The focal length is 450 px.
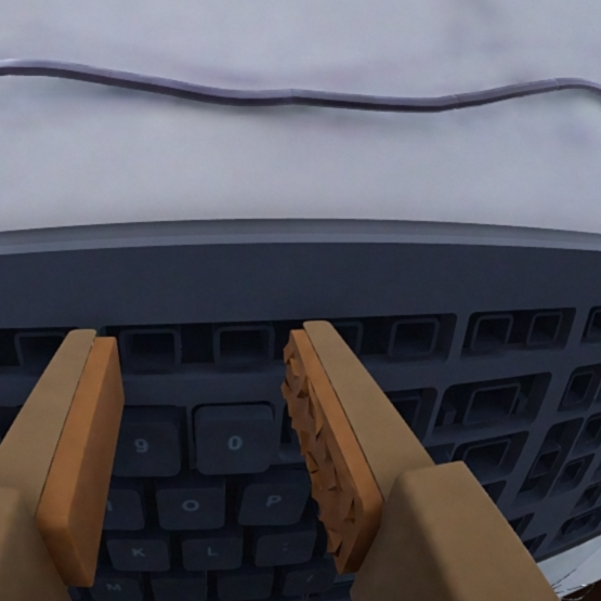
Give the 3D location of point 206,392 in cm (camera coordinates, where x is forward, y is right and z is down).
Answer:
(8.5, -1.8, 1.8)

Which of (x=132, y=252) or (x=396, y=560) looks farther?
(x=132, y=252)

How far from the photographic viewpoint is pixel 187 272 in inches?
2.95

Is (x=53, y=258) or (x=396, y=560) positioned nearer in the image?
(x=396, y=560)

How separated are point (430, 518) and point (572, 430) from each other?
12.8 cm

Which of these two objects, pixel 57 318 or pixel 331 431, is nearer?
pixel 331 431

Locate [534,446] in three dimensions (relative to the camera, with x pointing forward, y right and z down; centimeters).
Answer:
(11.9, 7.3, 4.2)

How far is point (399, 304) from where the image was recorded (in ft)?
0.287

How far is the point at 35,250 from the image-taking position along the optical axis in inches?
2.65

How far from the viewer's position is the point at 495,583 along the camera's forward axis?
1.00 inches

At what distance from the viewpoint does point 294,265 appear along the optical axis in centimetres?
7.9

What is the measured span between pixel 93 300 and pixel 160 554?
0.070 m

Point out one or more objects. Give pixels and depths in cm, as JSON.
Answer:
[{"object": "dark keycap", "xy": [219, 451], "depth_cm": 8.7}]

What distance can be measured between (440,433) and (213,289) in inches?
2.81

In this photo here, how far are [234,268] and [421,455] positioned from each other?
0.046 metres

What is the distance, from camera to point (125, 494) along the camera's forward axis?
0.086 m

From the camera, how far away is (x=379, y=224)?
0.097 meters

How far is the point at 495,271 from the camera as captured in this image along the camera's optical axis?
90 mm
